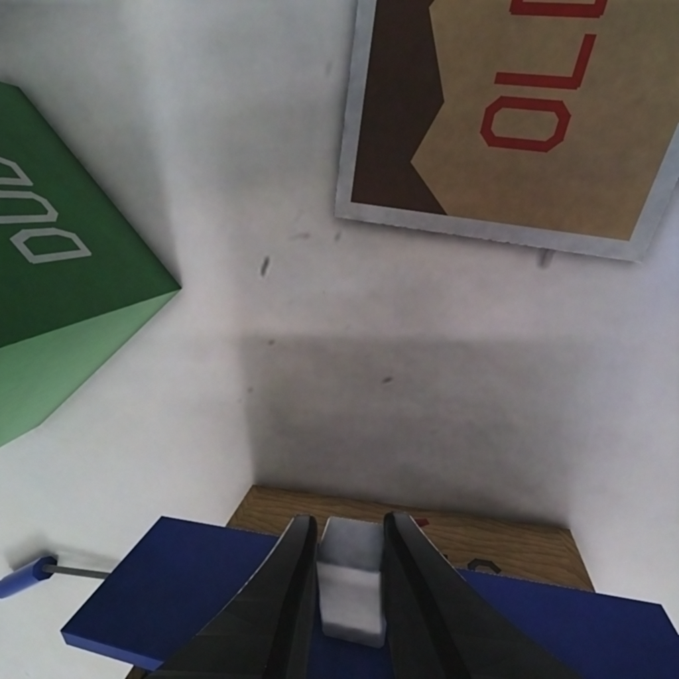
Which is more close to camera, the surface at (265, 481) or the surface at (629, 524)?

The surface at (629, 524).

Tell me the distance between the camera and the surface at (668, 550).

16.7 centimeters.

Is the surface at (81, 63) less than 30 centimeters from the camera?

Yes.

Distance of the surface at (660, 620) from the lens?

9.1 centimeters.

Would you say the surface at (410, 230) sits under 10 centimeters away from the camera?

No.

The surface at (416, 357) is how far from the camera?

16.5 centimeters.

